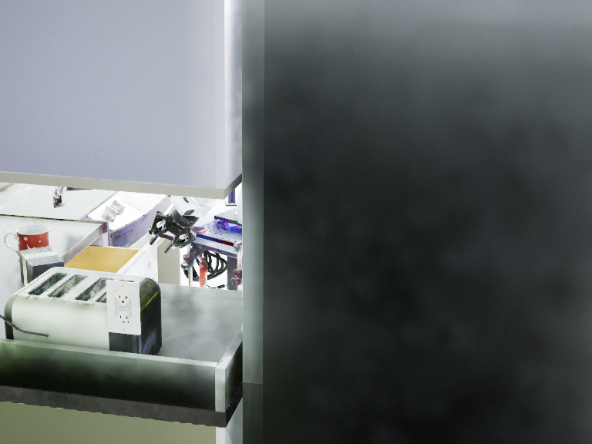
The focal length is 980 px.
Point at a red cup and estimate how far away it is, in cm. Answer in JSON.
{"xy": [37, 239], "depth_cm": 281.0}
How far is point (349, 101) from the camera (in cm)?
182.7
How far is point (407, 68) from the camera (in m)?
1.788
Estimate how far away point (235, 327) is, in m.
2.434
